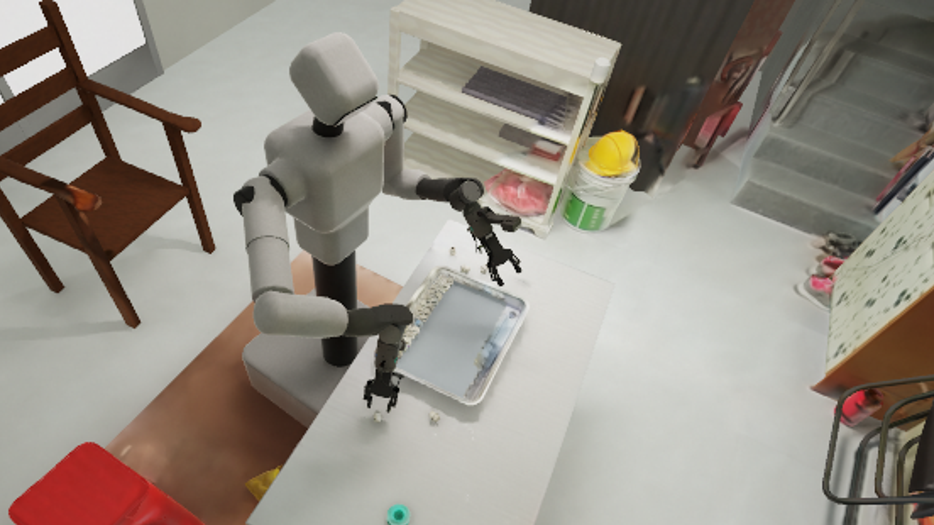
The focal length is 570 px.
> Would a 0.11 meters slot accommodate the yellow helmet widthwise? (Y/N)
N
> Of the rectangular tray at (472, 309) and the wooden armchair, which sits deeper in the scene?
the wooden armchair
